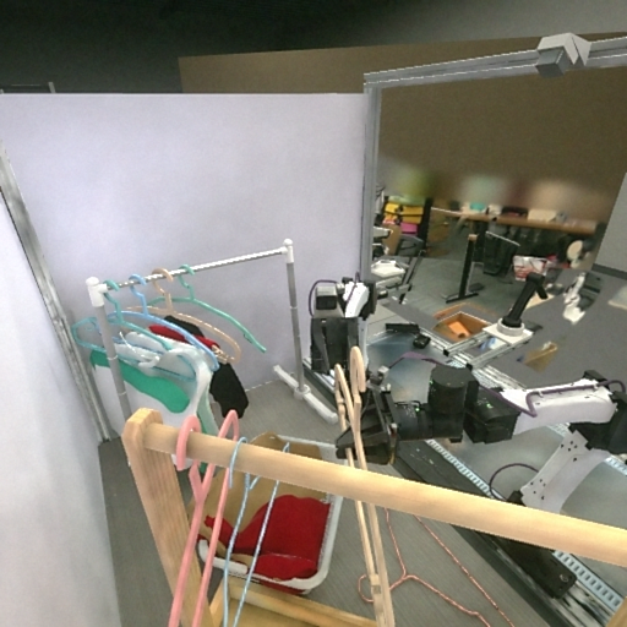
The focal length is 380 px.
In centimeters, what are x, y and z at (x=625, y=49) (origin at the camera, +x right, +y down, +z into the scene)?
(55.2, -46.7, 67.5)

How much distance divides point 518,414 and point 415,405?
0.520ft

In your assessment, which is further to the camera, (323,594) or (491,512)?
(323,594)

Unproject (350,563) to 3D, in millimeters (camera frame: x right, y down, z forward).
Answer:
(83, 555, 845)

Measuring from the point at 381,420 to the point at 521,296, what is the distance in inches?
50.59

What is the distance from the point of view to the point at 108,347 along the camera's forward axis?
3.027 feet

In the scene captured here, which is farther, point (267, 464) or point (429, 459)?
point (429, 459)

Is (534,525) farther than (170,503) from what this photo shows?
No

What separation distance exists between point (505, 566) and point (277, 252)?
0.925 m

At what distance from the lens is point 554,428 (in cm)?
119.9

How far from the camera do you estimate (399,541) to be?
88.7cm

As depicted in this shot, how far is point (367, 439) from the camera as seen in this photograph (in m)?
0.572

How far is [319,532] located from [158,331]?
0.652 m

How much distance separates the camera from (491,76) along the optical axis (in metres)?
0.877

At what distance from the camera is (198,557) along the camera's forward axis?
86.1 cm

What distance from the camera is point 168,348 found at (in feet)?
2.891

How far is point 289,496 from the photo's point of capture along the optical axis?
0.859m
